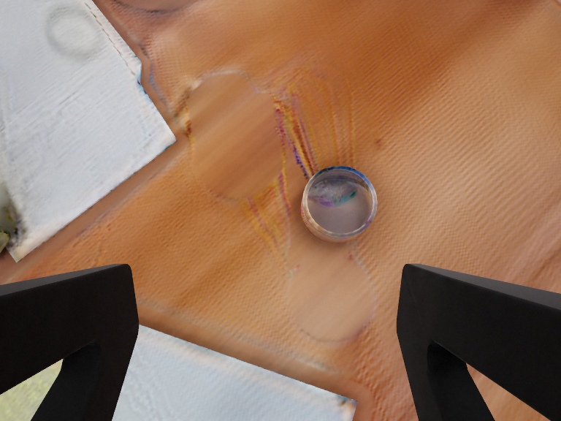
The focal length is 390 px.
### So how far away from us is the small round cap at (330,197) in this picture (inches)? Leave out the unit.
6.0

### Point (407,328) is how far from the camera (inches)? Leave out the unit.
2.6

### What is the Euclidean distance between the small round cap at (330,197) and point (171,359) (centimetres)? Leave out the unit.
8.2

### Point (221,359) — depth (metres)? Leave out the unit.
0.136

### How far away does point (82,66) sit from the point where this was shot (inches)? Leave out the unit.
6.5

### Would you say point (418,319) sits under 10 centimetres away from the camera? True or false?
True.

